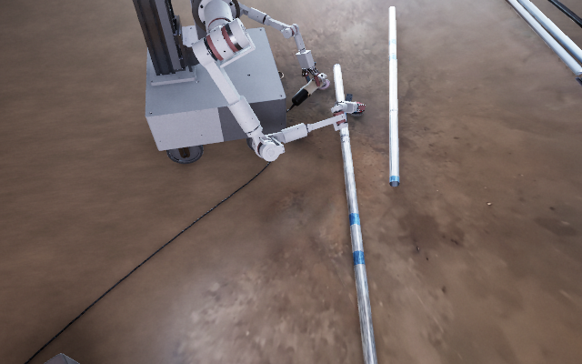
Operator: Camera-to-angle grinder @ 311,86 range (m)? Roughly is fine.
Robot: 2.1 m
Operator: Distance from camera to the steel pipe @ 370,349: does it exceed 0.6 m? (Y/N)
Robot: Y
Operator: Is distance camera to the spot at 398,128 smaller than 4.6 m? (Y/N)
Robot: Y
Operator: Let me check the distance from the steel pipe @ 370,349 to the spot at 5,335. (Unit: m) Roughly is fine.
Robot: 1.3 m
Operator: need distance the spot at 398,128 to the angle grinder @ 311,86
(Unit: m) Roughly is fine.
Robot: 0.5 m
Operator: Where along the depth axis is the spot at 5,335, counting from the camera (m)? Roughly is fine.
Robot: 1.4 m
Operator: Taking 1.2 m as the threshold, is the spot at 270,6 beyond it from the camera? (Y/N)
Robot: Y
